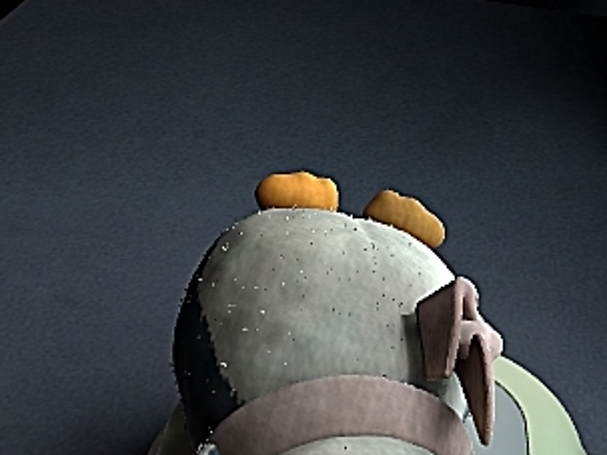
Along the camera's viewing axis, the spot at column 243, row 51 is 86.0 cm out.
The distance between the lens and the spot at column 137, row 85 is 81.5 cm.
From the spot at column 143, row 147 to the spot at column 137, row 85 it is 8.9 cm.
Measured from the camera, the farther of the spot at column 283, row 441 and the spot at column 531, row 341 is the spot at column 531, row 341.
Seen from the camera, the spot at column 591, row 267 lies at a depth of 63.0 cm.
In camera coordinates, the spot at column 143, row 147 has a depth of 74.4 cm.
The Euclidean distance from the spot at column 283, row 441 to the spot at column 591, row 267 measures 34.8 cm.
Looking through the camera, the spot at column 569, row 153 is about 73.5 cm away.
